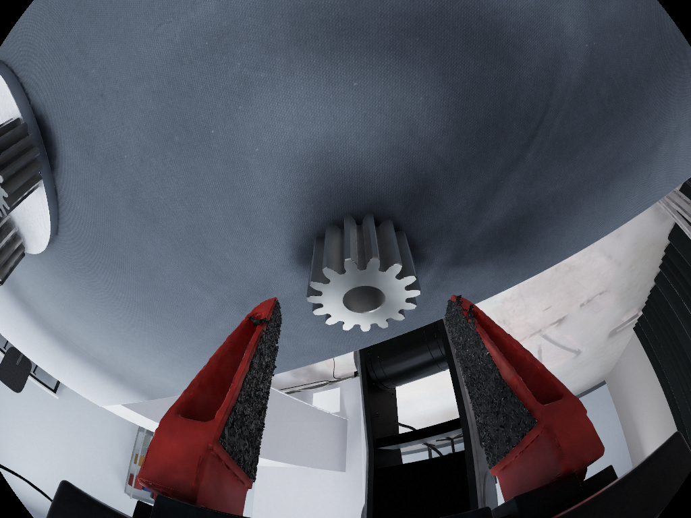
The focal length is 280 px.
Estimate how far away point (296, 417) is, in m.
1.53
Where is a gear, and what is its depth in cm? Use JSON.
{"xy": [360, 281], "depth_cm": 9.4}
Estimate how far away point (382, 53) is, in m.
0.07
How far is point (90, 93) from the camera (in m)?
0.06
